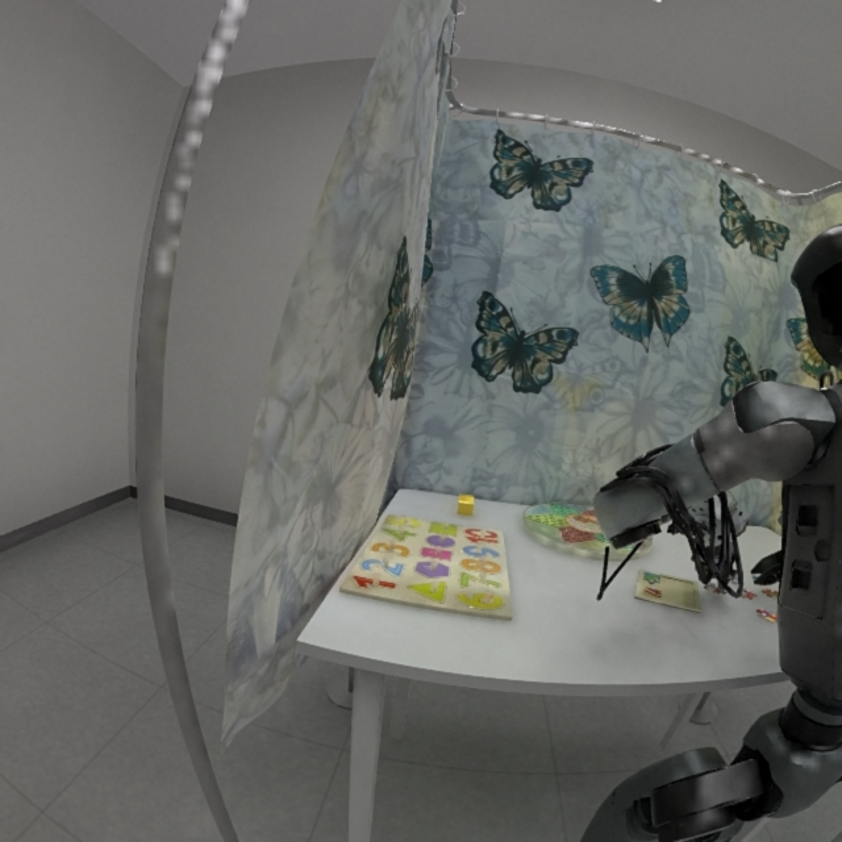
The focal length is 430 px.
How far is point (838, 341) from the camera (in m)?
0.30
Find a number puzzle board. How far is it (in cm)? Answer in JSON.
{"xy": [411, 559], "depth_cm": 59.6}
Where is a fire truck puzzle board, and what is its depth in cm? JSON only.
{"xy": [686, 596], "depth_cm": 54.1}
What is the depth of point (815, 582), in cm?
24.8
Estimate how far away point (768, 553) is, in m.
0.70
